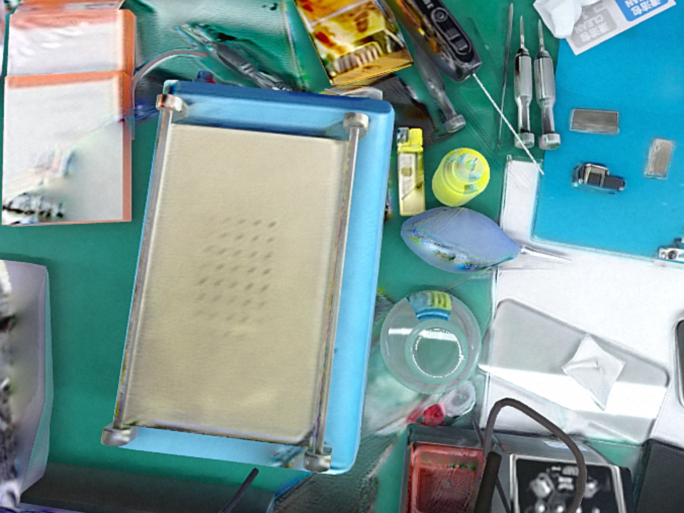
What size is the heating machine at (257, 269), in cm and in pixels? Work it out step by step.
Physical size ≈ 24.4 cm
Edges: (227, 460), (287, 91)
Size in the image = sqrt((287 - 227)^2 + (460 - 91)^2) = 374 px
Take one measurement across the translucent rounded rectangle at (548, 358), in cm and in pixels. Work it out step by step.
Physical size ≈ 14.3 cm
Edges: (487, 331), (660, 407)
Size in the image = sqrt((660 - 487)^2 + (407 - 331)^2) = 189 px
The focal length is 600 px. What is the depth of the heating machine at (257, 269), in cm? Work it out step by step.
Depth = focal length * physical size / size in the image = 600 * 24.4 / 374 = 39.1 cm
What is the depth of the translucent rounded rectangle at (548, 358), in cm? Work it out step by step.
Depth = focal length * physical size / size in the image = 600 * 14.3 / 189 = 45.4 cm
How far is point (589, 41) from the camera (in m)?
0.499
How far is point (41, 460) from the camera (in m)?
0.446
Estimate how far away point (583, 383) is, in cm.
45.0
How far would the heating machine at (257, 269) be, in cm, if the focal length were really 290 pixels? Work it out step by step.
Depth = focal length * physical size / size in the image = 290 * 24.4 / 374 = 18.9 cm
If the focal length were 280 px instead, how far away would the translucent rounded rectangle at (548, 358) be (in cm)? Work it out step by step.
Depth = focal length * physical size / size in the image = 280 * 14.3 / 189 = 21.2 cm
